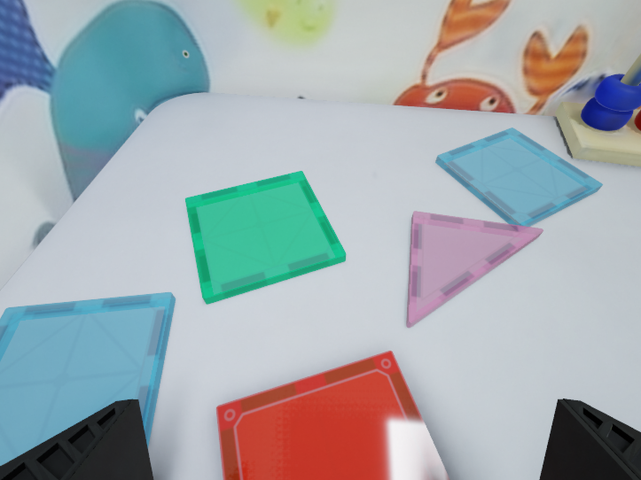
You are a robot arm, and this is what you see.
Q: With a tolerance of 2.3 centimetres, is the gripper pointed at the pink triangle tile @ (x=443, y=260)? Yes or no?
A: no
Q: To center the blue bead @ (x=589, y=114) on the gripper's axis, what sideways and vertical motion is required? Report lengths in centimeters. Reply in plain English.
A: 18 centimetres to the right and 9 centimetres up, then it's aligned.
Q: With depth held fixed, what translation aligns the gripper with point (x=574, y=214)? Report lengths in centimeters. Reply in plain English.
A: 15 centimetres to the right and 3 centimetres up in the gripper frame.
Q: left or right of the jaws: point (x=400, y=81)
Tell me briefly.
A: Confirmed: right.
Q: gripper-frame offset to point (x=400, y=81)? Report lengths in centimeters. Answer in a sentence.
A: Move the gripper 6 centimetres to the right, 12 centimetres up and 23 centimetres forward.
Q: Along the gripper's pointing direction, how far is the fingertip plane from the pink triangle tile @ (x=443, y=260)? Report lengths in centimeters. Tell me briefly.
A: Approximately 9 centimetres.
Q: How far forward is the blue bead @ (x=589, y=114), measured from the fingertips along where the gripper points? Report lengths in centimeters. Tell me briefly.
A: I'd say 18 centimetres.
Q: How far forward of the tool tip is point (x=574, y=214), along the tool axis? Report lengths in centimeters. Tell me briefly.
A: About 13 centimetres, forward only.
